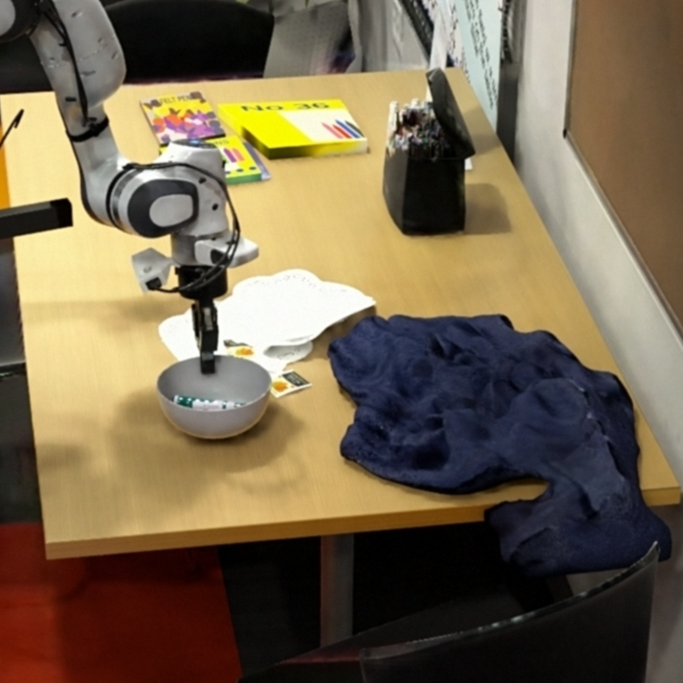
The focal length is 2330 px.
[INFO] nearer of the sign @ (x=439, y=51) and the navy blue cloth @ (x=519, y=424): the navy blue cloth
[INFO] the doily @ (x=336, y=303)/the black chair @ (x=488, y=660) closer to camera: the black chair
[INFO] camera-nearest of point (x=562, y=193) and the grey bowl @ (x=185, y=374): the grey bowl @ (x=185, y=374)
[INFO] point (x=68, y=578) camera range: 4.40 meters
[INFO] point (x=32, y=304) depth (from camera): 3.80 meters
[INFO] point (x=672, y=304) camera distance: 3.42 meters
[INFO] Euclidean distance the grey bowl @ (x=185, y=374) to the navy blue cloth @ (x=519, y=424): 0.52 meters
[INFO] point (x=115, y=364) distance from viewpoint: 3.64 meters
